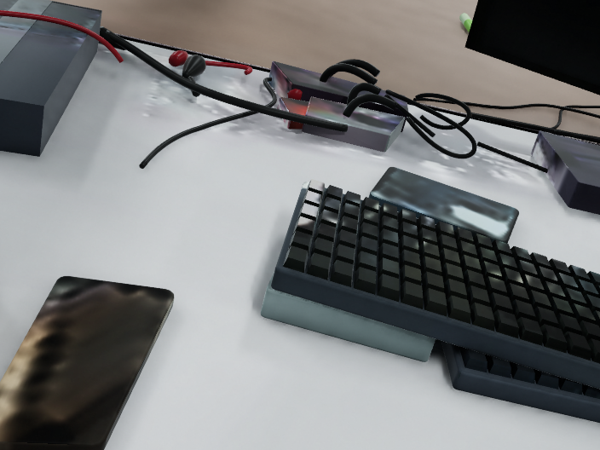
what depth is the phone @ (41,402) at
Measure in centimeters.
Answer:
The estimated depth of the phone @ (41,402) from the camera is 39.6 cm.
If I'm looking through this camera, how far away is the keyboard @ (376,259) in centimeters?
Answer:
The camera depth at the keyboard @ (376,259) is 50.9 cm.
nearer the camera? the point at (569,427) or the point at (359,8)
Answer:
Of the point at (569,427) and the point at (359,8), the camera is closer to the point at (569,427).
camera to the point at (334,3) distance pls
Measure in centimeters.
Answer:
Along the camera's viewing axis, the point at (334,3) is 119.5 cm out.
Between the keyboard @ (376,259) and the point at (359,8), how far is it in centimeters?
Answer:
From the point at (359,8) to the keyboard @ (376,259) it is 77.3 cm.
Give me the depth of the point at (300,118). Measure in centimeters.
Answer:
Along the camera's viewing axis, the point at (300,118) is 74.5 cm out.
